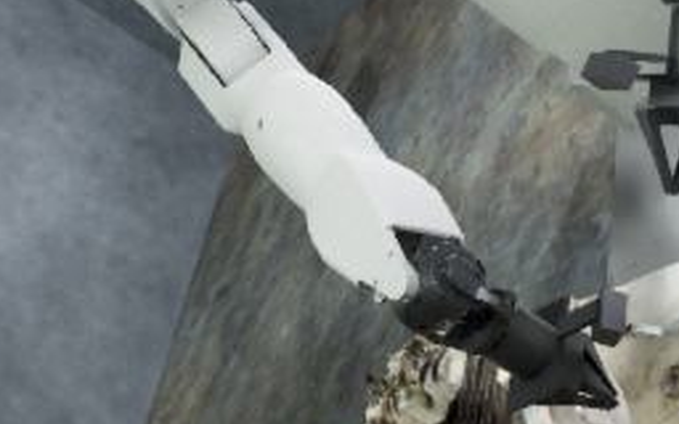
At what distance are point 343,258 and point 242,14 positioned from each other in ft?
1.179

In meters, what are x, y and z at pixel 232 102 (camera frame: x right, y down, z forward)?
(-0.107, -0.111, 1.288)

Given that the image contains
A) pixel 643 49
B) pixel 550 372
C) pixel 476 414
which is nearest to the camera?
pixel 550 372

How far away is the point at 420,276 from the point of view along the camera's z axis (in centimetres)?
103.2

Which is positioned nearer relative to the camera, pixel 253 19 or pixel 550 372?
pixel 550 372

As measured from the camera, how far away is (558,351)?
3.542 ft

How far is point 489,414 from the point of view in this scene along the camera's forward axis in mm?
1204

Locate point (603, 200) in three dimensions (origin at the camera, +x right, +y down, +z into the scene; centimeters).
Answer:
(44.8, -2.1, 209.2)

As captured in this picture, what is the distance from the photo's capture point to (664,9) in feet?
4.128

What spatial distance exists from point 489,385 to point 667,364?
182 mm

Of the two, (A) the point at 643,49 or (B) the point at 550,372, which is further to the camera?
(A) the point at 643,49

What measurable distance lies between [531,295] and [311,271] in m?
0.957

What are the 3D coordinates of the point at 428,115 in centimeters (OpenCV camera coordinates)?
(20.6, -22.4, 290.1)

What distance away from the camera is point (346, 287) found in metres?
2.783

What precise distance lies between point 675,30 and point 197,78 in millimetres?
528

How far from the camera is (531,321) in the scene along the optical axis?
1.078 m

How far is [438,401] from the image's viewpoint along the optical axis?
1.169 m

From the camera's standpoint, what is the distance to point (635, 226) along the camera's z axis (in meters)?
1.512

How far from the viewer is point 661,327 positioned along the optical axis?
126.0cm

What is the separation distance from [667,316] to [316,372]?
1482mm

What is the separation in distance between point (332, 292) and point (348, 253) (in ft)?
5.710

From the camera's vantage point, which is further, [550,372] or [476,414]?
[476,414]

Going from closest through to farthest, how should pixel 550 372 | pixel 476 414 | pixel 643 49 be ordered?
pixel 550 372 < pixel 476 414 < pixel 643 49
